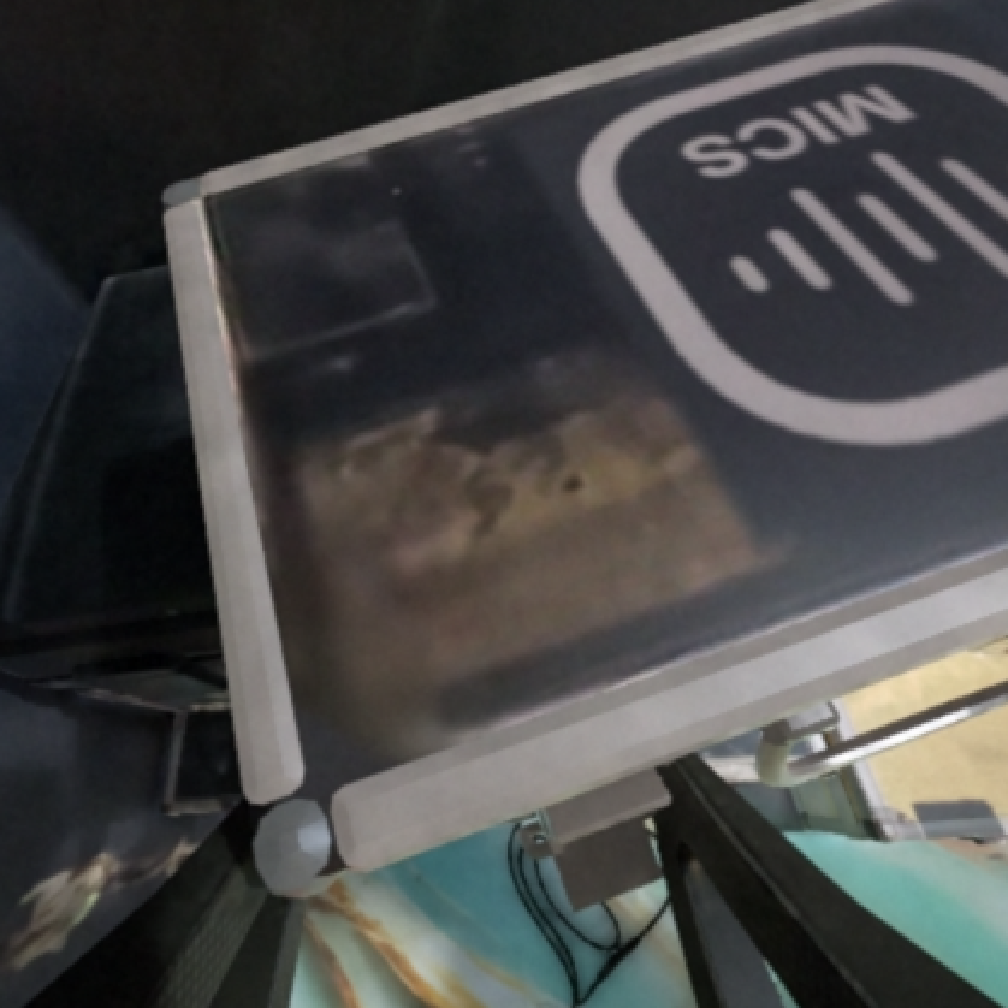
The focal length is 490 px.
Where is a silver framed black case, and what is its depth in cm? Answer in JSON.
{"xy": [665, 479], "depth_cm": 7.4}
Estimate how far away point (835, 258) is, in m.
0.09
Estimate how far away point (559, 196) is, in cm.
10.4
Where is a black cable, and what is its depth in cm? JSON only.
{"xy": [578, 1001], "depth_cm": 36.3}
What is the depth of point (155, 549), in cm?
20.6
